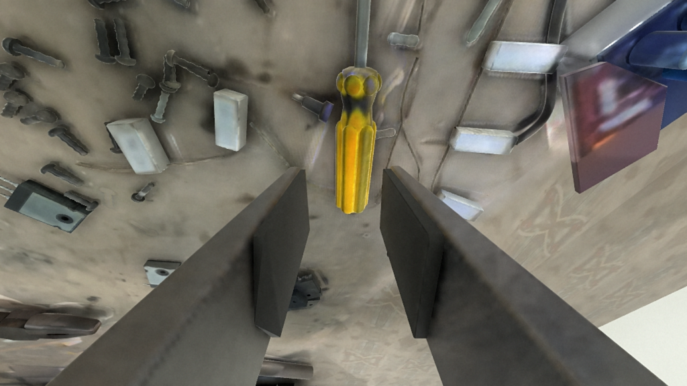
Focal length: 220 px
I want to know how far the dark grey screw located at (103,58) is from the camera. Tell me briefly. 7.7 centimetres from the camera.
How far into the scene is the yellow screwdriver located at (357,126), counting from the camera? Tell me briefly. Maybe 9.2 centimetres.
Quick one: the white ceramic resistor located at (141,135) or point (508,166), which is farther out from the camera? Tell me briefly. Point (508,166) sits farther back.
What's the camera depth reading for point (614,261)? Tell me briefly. Looks like 22.2 centimetres.
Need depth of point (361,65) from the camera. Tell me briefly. 8.3 centimetres or so.
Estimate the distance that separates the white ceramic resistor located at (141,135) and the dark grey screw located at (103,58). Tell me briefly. approx 2.7 centimetres
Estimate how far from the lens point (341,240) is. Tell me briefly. About 15.6 centimetres.
